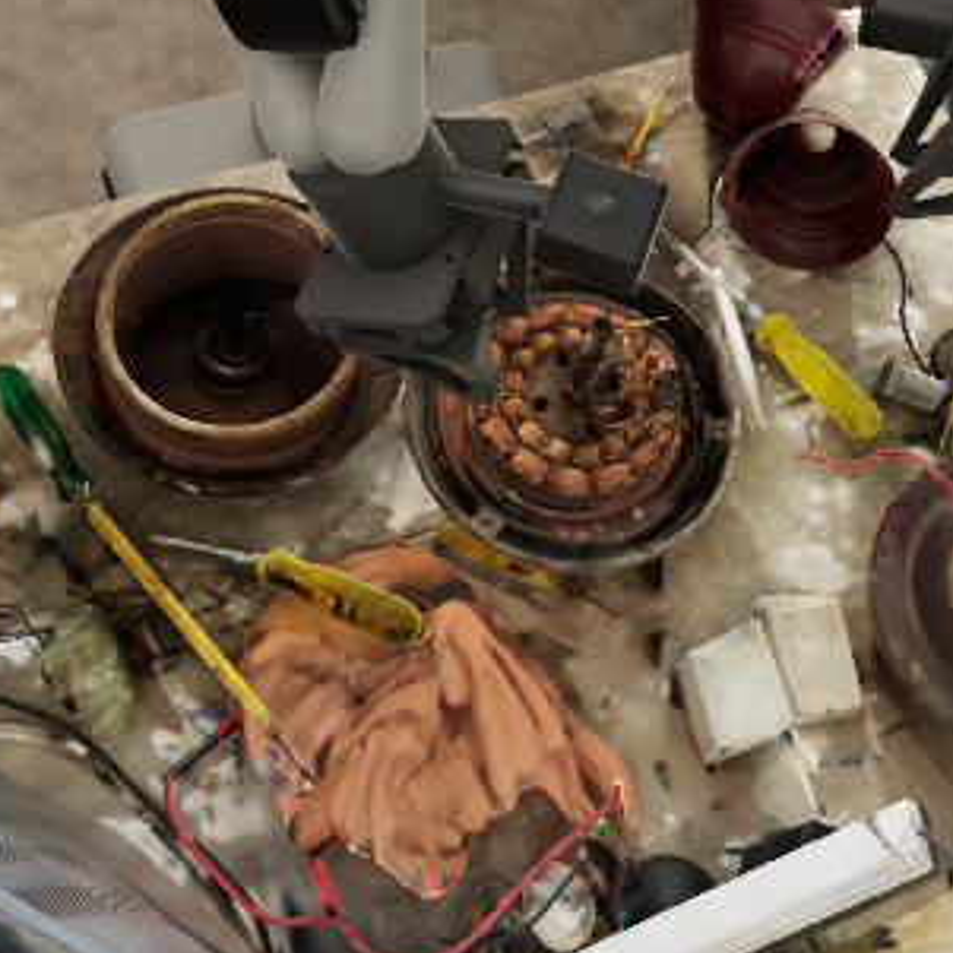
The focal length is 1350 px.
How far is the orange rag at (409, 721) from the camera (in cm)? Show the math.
Physical size: about 16.5 cm
Edge pixels: (269, 792), (534, 659)
Size in pixels = sqrt((534 - 269)^2 + (792 - 659)^2) = 297 px
Depth = focal length * physical size / size in pixels = 1350 * 16.5 / 297 = 75.0 cm
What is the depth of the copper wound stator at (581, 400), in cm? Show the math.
Physical size: about 12.5 cm
Edge pixels: (468, 424), (677, 381)
Size in pixels = sqrt((677 - 468)^2 + (424 - 381)^2) = 213 px
Depth = focal length * physical size / size in pixels = 1350 * 12.5 / 213 = 79.2 cm
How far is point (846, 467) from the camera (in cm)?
83.6
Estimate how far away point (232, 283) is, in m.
0.825
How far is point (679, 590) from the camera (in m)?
0.824
